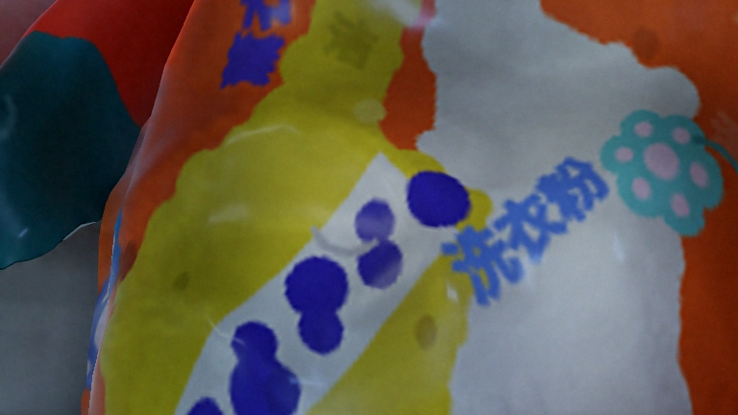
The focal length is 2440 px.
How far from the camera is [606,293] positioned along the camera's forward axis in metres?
0.480

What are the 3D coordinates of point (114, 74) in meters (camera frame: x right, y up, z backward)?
(-0.059, 0.031, -0.564)

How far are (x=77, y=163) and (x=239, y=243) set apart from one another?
0.288 ft

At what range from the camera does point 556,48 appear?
0.497 m

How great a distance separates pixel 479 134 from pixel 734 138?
0.052 m

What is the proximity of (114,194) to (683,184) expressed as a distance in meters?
0.137

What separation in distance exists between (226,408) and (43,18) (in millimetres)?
126

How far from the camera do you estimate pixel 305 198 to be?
0.481 meters

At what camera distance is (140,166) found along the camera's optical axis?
51.0cm

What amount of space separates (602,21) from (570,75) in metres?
0.013

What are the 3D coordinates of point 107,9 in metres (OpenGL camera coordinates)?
(-0.060, 0.046, -0.561)

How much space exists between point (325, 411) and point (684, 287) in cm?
7.7

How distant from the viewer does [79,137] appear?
556 millimetres

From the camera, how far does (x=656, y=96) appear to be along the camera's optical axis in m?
0.491

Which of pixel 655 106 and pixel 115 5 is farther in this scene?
pixel 115 5

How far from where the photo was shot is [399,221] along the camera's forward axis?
475 mm

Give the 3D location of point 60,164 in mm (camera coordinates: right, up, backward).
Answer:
(-70, 10, -552)

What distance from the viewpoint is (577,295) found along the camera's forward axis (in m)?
0.480

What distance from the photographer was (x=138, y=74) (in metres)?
0.570

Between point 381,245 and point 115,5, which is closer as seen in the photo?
point 381,245
